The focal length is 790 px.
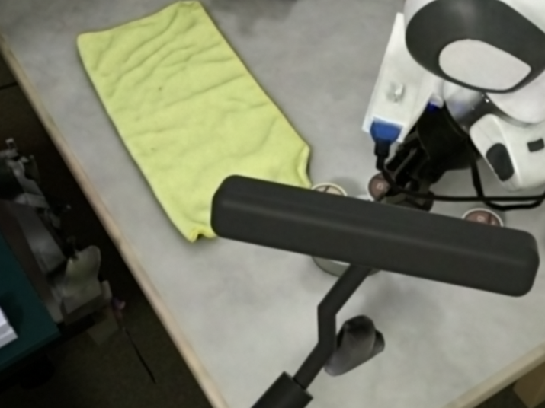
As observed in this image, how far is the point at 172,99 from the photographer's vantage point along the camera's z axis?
3.572 ft

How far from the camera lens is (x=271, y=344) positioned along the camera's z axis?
0.88 metres

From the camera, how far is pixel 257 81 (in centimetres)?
111.6

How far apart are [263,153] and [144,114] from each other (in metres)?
0.18

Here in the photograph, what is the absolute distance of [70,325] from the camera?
0.93 m

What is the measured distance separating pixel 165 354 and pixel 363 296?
2.950 ft

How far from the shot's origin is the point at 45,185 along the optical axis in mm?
2004

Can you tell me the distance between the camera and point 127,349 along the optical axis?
67.72 inches

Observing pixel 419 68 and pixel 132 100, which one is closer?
pixel 419 68

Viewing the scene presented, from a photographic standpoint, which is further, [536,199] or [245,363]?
[245,363]

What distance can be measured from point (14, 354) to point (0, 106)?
1417mm

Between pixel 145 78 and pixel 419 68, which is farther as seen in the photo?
pixel 145 78

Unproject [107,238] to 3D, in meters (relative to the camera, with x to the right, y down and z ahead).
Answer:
(-0.389, 0.083, 1.897)

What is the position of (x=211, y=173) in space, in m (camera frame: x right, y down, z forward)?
(-0.077, -0.039, 1.010)

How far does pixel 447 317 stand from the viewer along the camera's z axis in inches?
34.60

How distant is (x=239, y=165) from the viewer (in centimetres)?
101.3

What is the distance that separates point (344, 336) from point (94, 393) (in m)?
1.28
